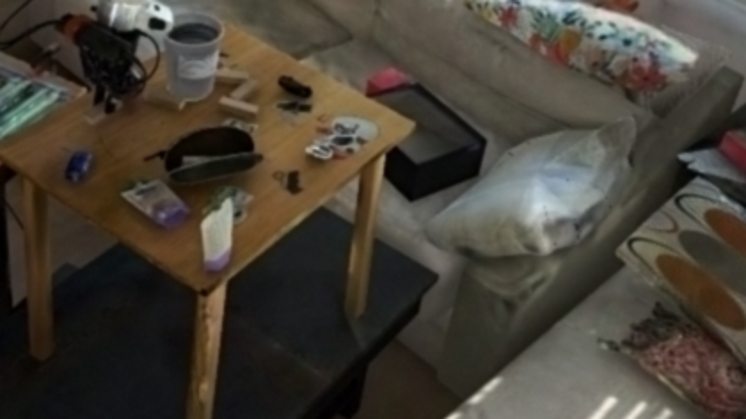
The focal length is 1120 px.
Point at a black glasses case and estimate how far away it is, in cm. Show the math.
Location: (231, 157)
Edges: (163, 164), (253, 142)
Size in pixels = sqrt((253 - 163)^2 + (164 - 142)^2) = 93 px
Real size ≈ 16.5 cm
Depth = focal length * real size / size in pixels = 1120 * 16.5 / 93 = 198.7 cm
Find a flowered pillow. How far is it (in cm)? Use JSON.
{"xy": [619, 63], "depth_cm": 289.9}
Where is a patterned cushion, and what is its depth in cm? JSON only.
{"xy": [738, 252], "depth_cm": 249.5}
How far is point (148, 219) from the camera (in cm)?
186.2
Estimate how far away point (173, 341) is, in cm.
234.5
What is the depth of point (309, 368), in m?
2.336
